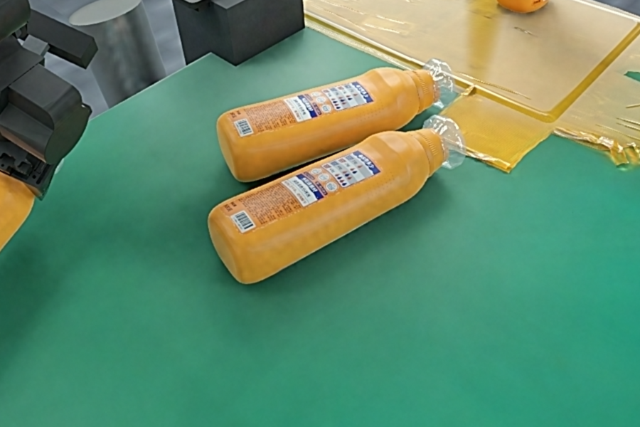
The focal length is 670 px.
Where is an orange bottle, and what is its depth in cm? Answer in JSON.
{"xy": [259, 241], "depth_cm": 63.4}
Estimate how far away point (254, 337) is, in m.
0.63
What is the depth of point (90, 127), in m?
0.89
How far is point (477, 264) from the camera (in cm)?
67.7
